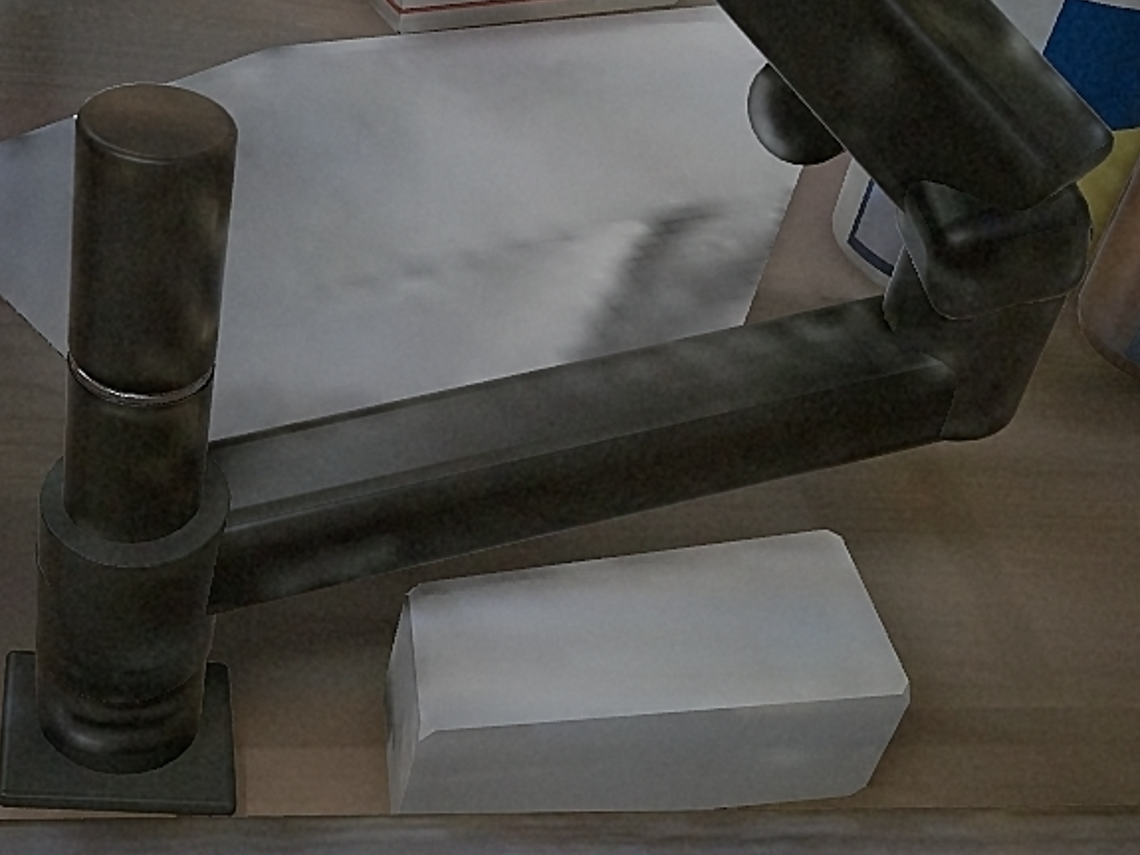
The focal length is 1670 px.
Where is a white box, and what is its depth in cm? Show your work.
Location: (801, 683)
Edges: (382, 706), (897, 657)
Size in pixels = √((897 − 382)² + (706 − 657)²) = 517 px
Actual size ≈ 14.8 cm
Distance from the camera = focal length × actual size / size in pixels = 1670 × 14.8 / 517 = 47.8 cm
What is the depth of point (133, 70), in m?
0.78
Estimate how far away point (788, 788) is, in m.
0.48
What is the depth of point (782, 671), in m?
0.47
